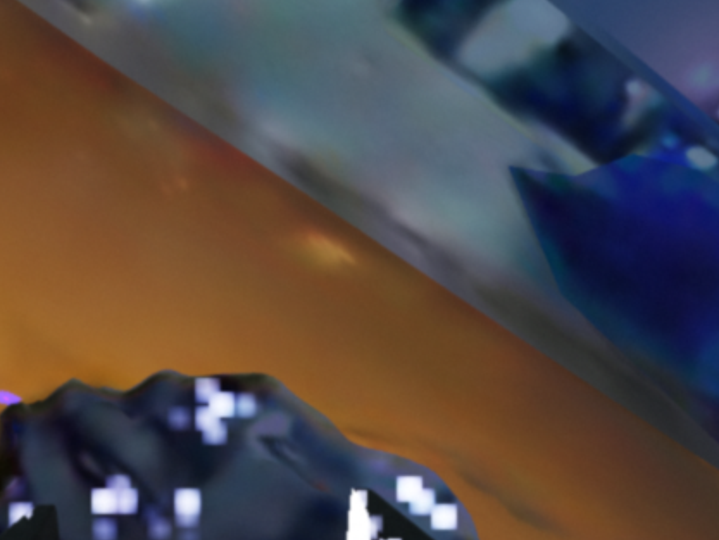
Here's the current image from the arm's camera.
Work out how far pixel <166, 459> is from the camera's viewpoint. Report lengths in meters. 1.111 m
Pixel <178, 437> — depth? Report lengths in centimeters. 115.0 cm
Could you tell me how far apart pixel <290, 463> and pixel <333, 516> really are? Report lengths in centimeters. 11.7 cm
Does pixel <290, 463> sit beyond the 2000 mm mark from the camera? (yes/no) no
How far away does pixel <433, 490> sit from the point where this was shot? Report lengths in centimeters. 116.7 cm
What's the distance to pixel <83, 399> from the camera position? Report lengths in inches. 47.7 in
